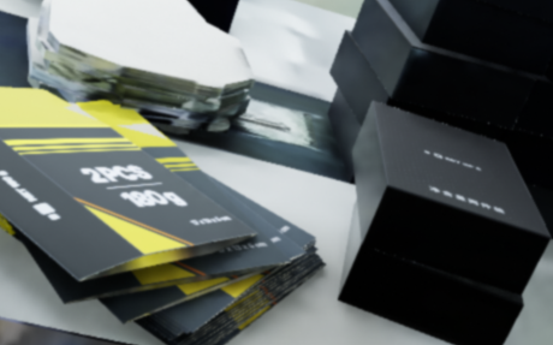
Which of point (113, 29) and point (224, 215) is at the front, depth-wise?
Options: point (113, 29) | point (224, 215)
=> point (224, 215)
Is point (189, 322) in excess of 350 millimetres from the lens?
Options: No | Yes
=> Yes
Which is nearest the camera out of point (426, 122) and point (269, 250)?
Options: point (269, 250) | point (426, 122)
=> point (269, 250)
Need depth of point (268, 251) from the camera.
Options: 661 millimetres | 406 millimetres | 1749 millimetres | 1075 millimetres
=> 661 millimetres
